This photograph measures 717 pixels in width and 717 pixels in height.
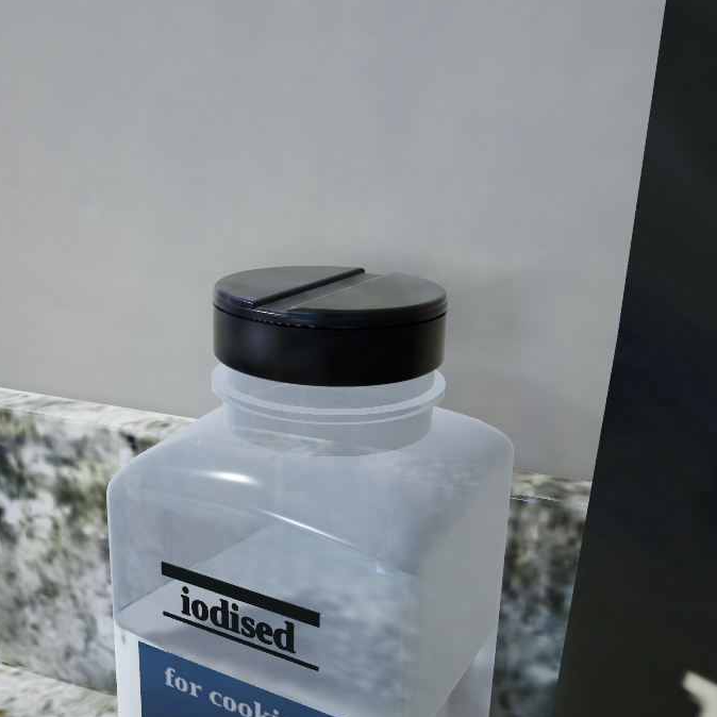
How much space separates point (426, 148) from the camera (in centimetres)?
23.0

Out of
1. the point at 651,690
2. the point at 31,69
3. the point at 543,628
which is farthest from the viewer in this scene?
the point at 31,69

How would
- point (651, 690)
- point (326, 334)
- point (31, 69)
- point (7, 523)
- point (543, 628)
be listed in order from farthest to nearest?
point (7, 523), point (31, 69), point (543, 628), point (326, 334), point (651, 690)

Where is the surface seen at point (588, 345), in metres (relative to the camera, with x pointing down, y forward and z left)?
(-0.004, 0.229, -0.064)

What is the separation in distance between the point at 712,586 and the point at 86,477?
0.734ft

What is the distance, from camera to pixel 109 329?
0.915 feet

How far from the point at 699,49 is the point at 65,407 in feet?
0.79

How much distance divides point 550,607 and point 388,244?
114 mm

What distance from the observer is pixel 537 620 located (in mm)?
235

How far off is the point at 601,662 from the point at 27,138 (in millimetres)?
243

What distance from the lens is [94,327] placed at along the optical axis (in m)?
0.28

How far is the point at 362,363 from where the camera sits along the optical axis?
0.16 meters

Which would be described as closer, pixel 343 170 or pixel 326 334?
pixel 326 334

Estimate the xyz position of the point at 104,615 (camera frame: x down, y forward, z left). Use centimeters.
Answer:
(9.1, 28.7, 8.9)

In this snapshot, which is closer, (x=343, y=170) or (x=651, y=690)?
(x=651, y=690)

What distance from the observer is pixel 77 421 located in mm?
270

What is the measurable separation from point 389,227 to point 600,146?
0.202 ft

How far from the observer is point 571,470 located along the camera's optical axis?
0.24 meters

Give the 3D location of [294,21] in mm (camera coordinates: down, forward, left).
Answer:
(-96, 233, 18)

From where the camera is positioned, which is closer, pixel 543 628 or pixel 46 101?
pixel 543 628

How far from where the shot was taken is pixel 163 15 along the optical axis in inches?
9.62

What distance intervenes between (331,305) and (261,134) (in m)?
0.10

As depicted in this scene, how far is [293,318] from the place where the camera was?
15.9cm
